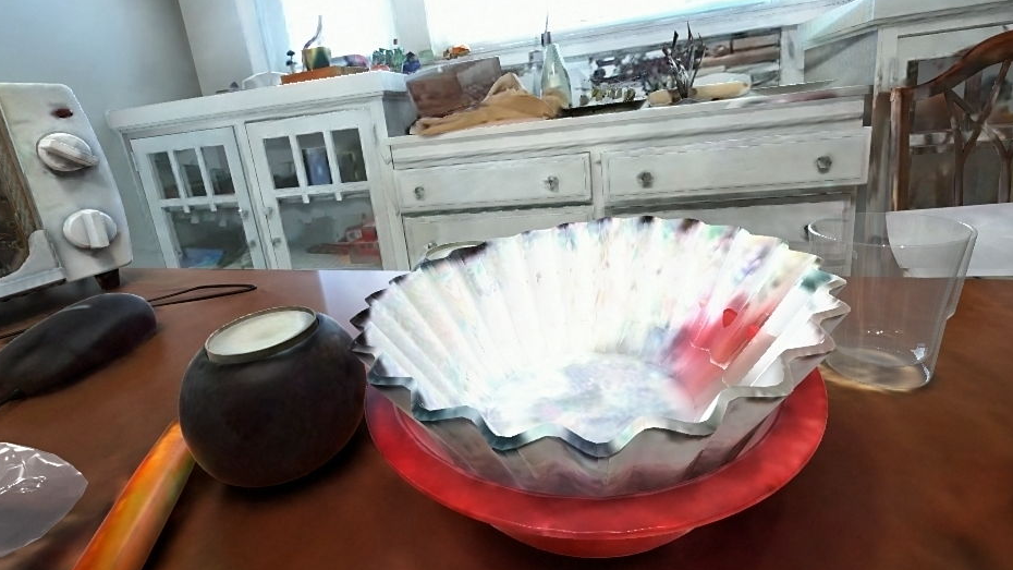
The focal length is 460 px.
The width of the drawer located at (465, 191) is 15 cm.
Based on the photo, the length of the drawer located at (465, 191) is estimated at 64 cm.
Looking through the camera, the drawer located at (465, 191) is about 148 cm away.
